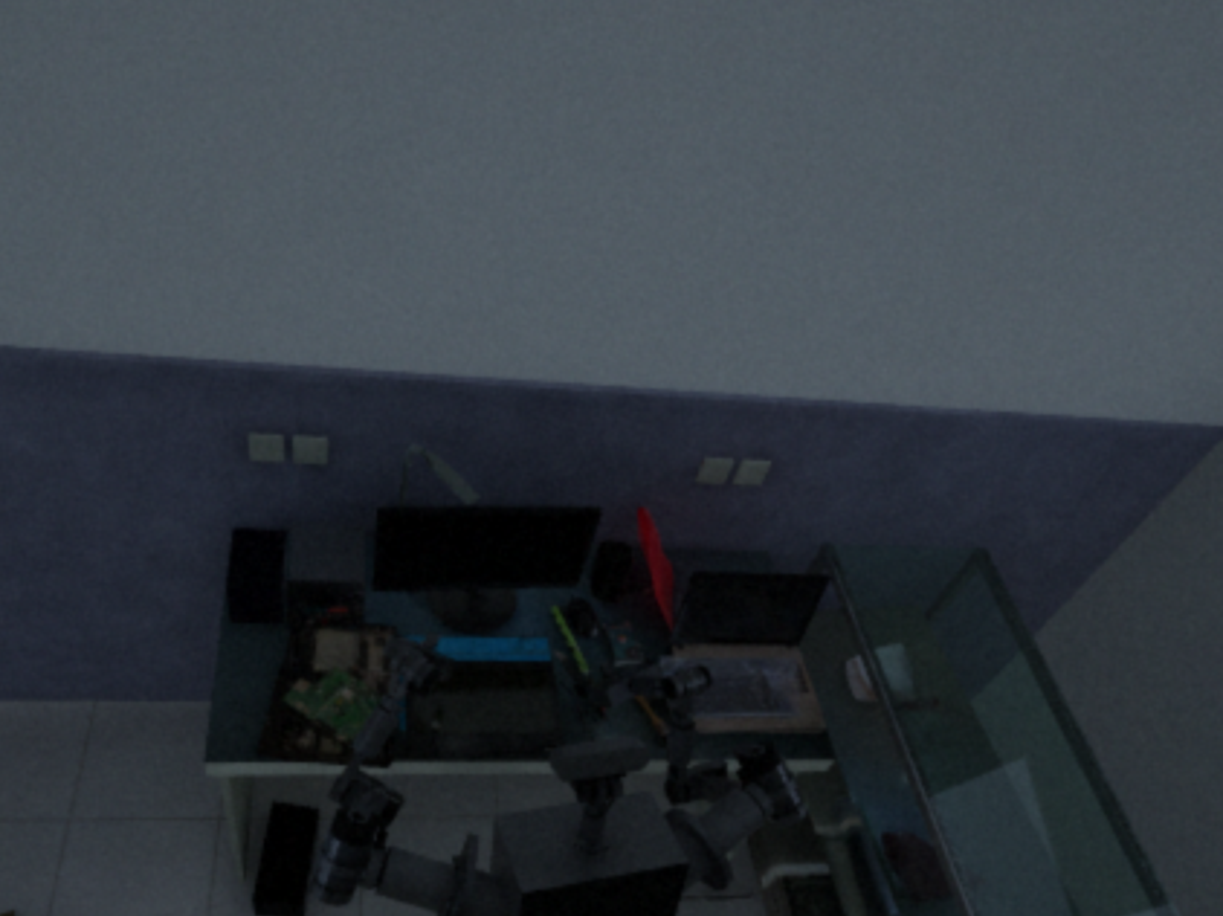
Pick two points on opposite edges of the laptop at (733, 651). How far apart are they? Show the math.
Actual size ~ 34.6 cm
Edge pixels: (669, 650), (799, 654)
Size in pixels = sqrt((799 - 669)**2 + (654 - 650)**2) = 130 px
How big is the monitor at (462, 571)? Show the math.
Actual size ~ 50.6 cm
Edge pixels: (373, 571), (581, 571)
Size in pixels = 581 - 373 = 208 px
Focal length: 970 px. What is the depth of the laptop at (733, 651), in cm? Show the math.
Distance = focal length * actual size / size in pixels = 970 * 34.6 / 130 = 258.2 cm
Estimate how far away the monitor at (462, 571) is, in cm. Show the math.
Distance = focal length * actual size / size in pixels = 970 * 50.6 / 208 = 236.0 cm
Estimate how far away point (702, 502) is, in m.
2.56
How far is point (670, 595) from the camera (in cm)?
256.0
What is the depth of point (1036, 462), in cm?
254.8
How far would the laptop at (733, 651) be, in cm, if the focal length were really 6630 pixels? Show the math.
Distance = focal length * actual size / size in pixels = 6630 * 34.6 / 130 = 1764.6 cm
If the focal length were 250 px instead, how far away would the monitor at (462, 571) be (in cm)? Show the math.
Distance = focal length * actual size / size in pixels = 250 * 50.6 / 208 = 60.8 cm
